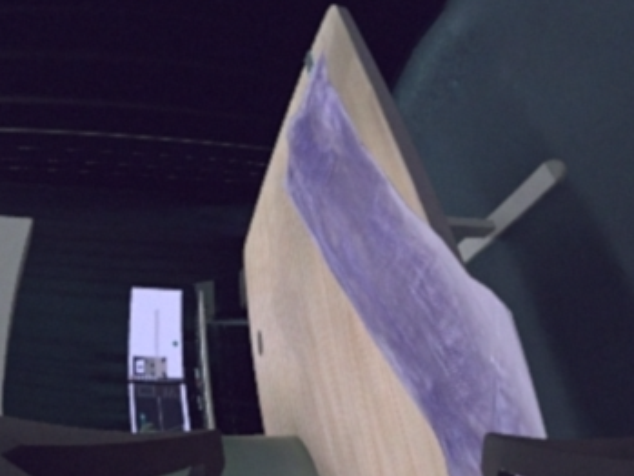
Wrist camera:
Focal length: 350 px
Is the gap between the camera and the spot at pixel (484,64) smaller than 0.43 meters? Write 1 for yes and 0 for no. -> 0
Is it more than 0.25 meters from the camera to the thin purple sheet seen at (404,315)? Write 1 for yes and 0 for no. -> 0
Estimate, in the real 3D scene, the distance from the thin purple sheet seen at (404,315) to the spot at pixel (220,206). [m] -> 1.809 meters
